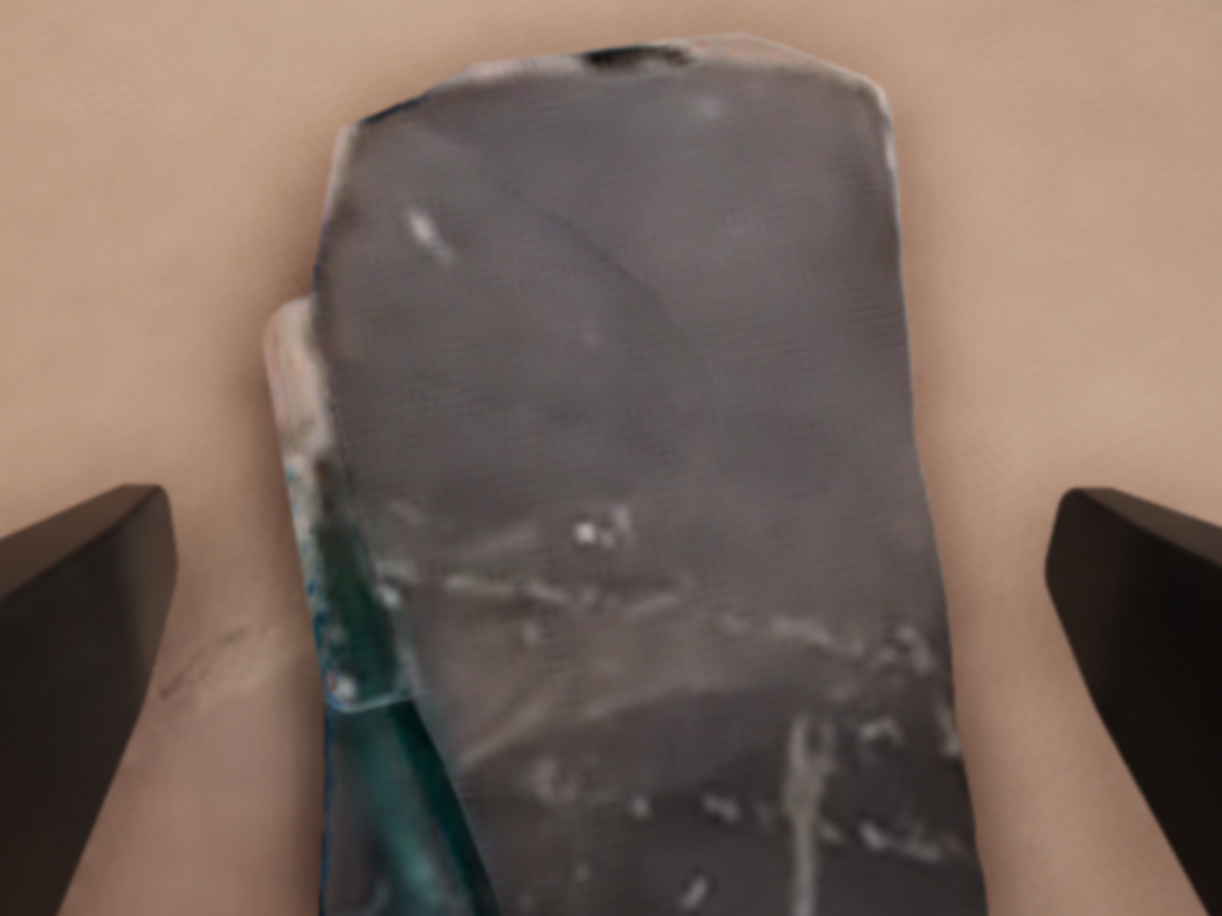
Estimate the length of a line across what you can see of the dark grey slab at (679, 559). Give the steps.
Physical size ≈ 6.3 cm
Edges: (309, 605), (933, 529)
Size in the image = √((933 − 309)² + (605 − 529)²) = 629 px
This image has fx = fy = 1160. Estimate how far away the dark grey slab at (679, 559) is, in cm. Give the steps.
Distance = focal length × physical size ÷ size in the image = 1160 × 6.3 ÷ 629 = 11.6 cm
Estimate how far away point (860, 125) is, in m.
0.13
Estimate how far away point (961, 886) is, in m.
0.11
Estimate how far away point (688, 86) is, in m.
0.13
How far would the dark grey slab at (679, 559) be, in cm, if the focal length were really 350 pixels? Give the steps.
Distance = focal length × physical size ÷ size in the image = 350 × 6.3 ÷ 629 = 3.5 cm
